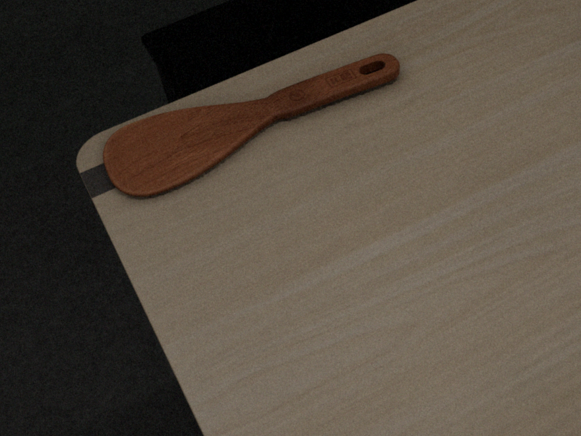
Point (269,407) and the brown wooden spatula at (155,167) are 199 mm apart.
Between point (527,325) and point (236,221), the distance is 191 mm.
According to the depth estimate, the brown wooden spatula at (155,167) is 588 mm from the camera.
